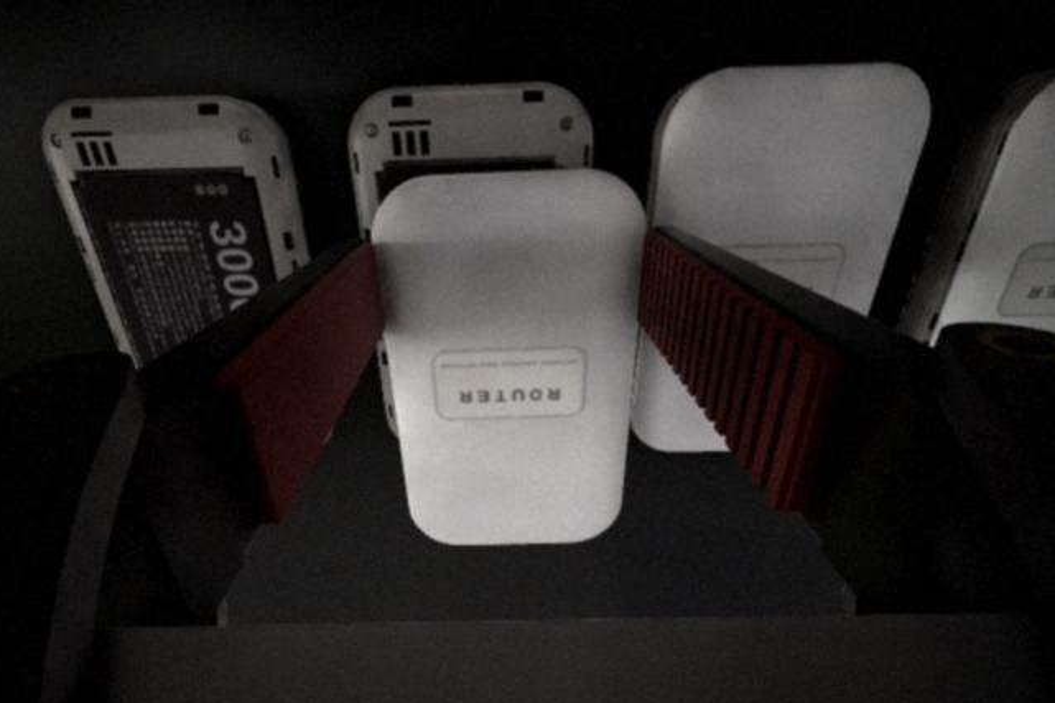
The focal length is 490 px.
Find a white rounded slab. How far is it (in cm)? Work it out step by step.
Location: (537, 305)
Endpoints: (388, 363), (634, 352)
Span in the image = sqrt((634 - 388)^2 + (363 - 352)^2) = 246 px
Actual span: about 6.2 cm
Distance from the camera = focal length * actual span / span in the image = 490 * 6.2 / 246 = 12.3 cm
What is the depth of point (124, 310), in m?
0.144
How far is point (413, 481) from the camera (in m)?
0.142
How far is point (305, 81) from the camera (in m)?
0.132
